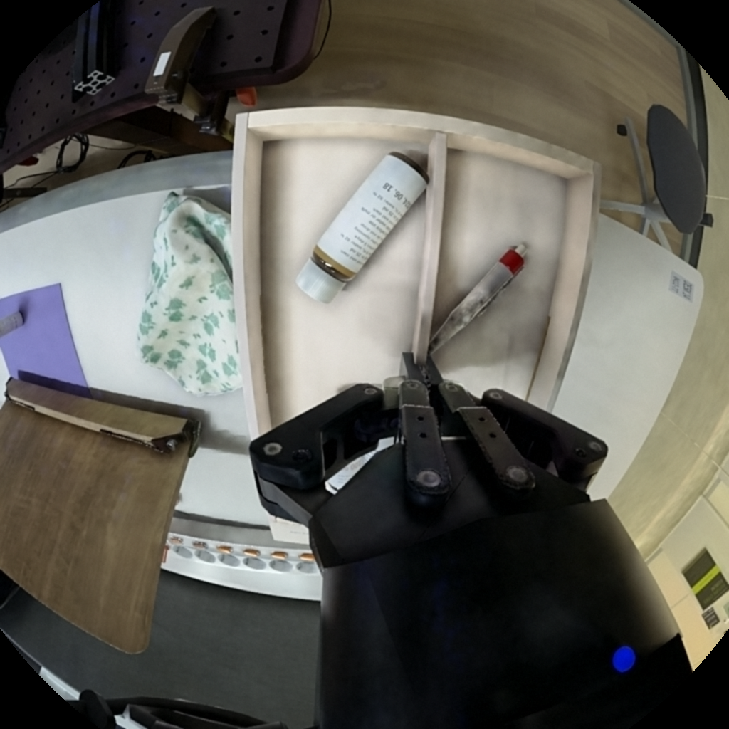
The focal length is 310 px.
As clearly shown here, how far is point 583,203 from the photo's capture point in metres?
0.119

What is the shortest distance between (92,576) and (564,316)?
44.4cm

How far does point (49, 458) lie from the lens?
0.230 metres

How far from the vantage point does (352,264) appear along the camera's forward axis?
13.3 centimetres

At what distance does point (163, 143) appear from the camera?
0.408 meters

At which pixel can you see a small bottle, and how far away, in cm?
(375, 207), 12.0 cm

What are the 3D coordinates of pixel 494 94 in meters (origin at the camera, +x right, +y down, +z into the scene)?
(0.425, -0.884, 0.677)

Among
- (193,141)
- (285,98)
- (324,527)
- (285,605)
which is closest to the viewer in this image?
(324,527)

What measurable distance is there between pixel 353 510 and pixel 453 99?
3.644ft

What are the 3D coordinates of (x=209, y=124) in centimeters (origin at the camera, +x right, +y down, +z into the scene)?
(-15.4, -23.9, 21.7)

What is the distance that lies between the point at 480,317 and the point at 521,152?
94 mm

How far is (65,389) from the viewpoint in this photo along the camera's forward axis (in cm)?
29.7

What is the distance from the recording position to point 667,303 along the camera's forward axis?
10.33 inches

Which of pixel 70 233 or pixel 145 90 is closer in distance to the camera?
pixel 145 90

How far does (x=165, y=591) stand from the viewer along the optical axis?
1.555 feet

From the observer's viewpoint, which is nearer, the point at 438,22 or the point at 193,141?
the point at 193,141

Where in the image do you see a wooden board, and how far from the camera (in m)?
(74, 452), 0.248 m

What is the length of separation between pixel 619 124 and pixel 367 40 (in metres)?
0.977

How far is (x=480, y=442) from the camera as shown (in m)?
0.088
